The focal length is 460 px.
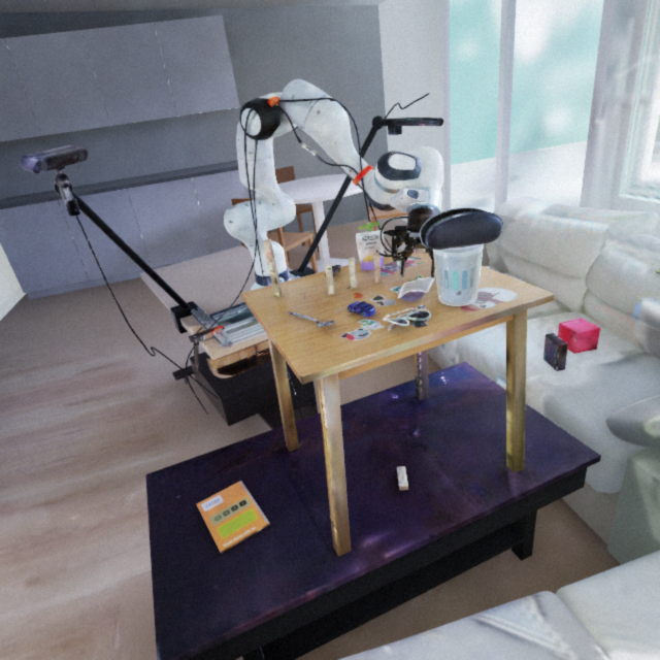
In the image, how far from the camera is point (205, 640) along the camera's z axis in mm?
967

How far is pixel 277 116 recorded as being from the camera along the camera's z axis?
1.209m

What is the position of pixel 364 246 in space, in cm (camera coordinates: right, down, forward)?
(9.6, -23.1, 127.4)

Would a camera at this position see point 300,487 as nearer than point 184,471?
Yes

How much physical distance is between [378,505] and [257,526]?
0.326 metres

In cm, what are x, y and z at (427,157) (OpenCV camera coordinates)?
(24.8, -44.0, 116.8)

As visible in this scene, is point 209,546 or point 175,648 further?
point 209,546

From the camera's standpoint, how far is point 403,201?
113.6cm

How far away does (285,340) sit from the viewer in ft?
3.210

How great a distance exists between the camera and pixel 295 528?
1.194 meters

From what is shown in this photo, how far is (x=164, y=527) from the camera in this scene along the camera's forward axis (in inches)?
49.21

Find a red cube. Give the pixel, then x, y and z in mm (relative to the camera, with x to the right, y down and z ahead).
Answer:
[579,342], at (989, 51, 1818)

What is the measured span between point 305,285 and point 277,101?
482 mm

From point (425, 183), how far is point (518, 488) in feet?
2.743

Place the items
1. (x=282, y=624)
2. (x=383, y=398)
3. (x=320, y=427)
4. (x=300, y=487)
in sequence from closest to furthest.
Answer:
(x=282, y=624) → (x=300, y=487) → (x=320, y=427) → (x=383, y=398)

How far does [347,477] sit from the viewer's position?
1.329 m

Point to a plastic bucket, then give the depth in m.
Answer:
[452,275], 0.986 m

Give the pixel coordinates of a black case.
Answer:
(437, 232)

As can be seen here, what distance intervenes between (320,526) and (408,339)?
0.591 meters

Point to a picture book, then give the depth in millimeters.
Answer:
(223, 522), 1231 millimeters

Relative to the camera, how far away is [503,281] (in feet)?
3.665
